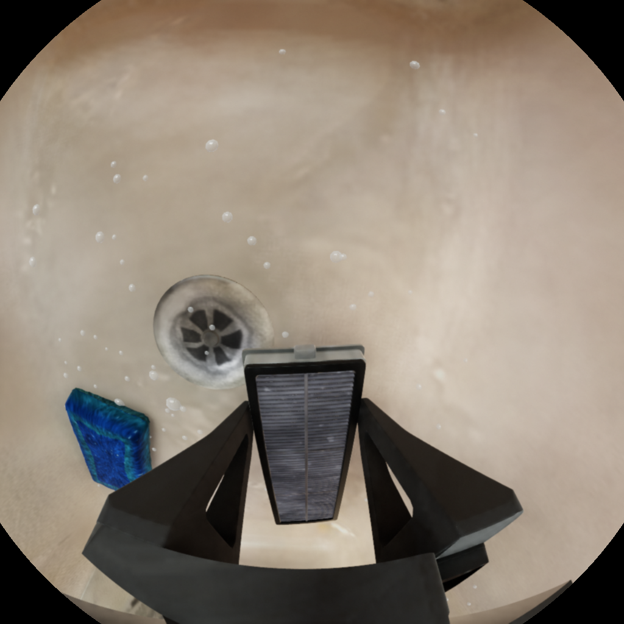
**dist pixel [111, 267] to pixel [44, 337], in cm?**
8 cm

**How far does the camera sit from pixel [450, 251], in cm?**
11 cm

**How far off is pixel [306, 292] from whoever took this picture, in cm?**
13 cm

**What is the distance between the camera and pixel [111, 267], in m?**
0.11 m

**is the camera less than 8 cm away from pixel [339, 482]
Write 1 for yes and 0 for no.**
0

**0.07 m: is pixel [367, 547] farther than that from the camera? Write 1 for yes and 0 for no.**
1

